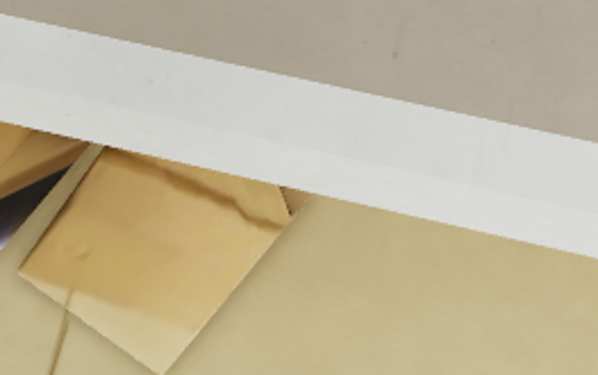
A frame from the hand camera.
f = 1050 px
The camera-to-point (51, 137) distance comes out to 34 inches.
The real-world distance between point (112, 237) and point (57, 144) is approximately 4 inches.
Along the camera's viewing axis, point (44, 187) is 36 inches out.
